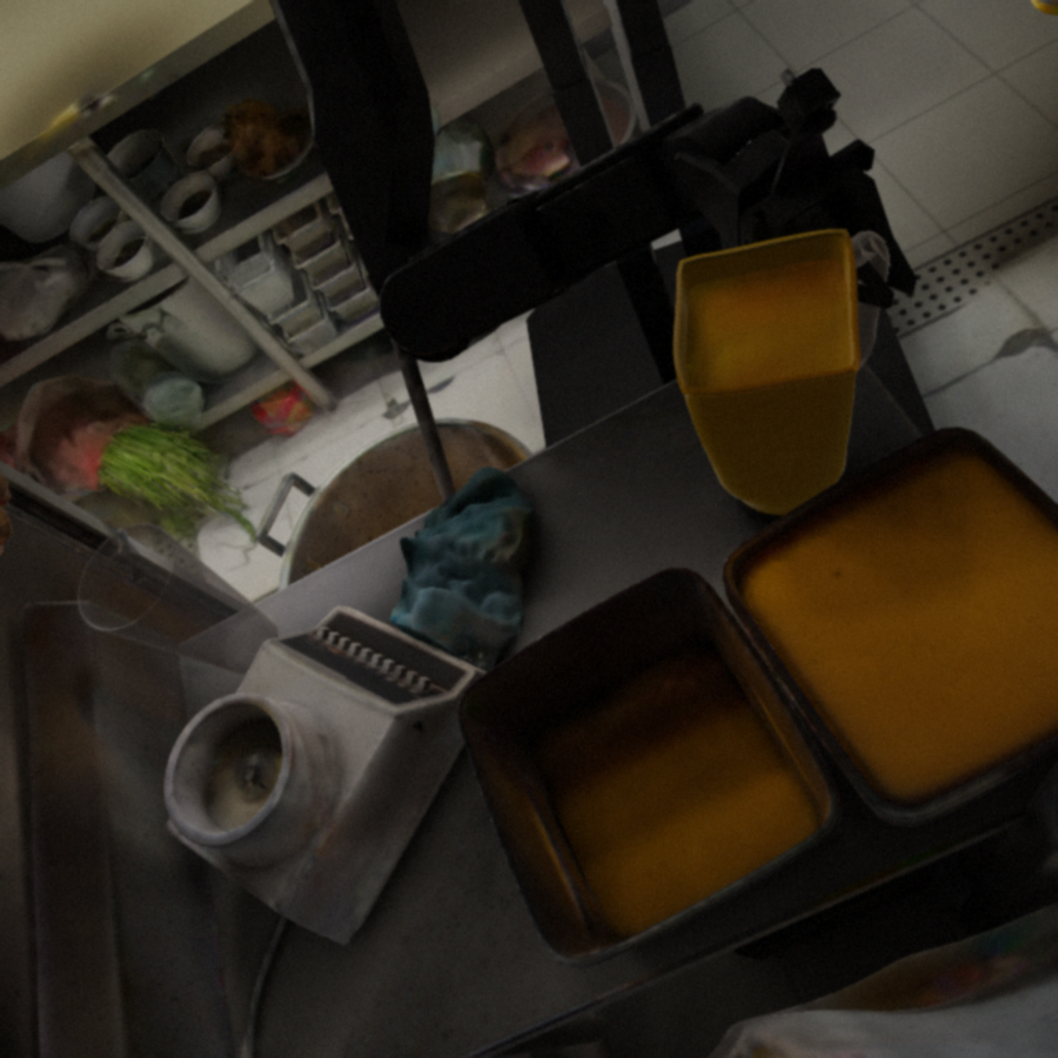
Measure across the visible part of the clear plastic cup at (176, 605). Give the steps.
Physical size ≈ 7.7 cm
Edge pixels: (146, 644), (208, 567)
Apparent size = √((208 - 146)² + (644 - 567)²) = 99 px
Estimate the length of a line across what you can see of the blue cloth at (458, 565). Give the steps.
Physical size ≈ 10.0 cm
Edge pixels: (405, 559), (522, 573)
Apparent size = √((522 - 405)² + (573 - 559)²) = 118 px
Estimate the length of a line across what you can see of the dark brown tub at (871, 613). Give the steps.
Physical size ≈ 20.4 cm
Edge pixels: (846, 476), (1027, 772)
Apparent size = √((1027 - 846)² + (772 - 476)²) = 347 px
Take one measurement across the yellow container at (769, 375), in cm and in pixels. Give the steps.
Physical size ≈ 10.1 cm
Edge pixels: (675, 370), (855, 380)
Apparent size = √((855 - 675)² + (380 - 370)²) = 180 px
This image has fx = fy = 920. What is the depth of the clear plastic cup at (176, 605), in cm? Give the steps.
Distance = focal length × physical size / apparent size = 920 × 7.7 / 99 = 71.6 cm
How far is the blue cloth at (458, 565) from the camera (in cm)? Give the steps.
Distance = focal length × physical size / apparent size = 920 × 10.0 / 118 = 78.0 cm
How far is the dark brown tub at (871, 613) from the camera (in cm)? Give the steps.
Distance = focal length × physical size / apparent size = 920 × 20.4 / 347 = 54.1 cm
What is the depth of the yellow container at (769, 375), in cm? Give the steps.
Distance = focal length × physical size / apparent size = 920 × 10.1 / 180 = 51.6 cm
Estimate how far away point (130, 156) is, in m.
1.826
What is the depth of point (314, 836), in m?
0.622
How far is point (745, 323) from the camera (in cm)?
57.6
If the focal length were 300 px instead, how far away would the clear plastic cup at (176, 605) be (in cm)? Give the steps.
Distance = focal length × physical size / apparent size = 300 × 7.7 / 99 = 23.3 cm
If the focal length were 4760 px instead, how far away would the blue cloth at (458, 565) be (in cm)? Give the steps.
Distance = focal length × physical size / apparent size = 4760 × 10.0 / 118 = 403.4 cm
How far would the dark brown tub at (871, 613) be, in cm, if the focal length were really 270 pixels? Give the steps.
Distance = focal length × physical size / apparent size = 270 × 20.4 / 347 = 15.9 cm
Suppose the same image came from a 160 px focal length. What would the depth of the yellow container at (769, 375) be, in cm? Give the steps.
Distance = focal length × physical size / apparent size = 160 × 10.1 / 180 = 9.0 cm
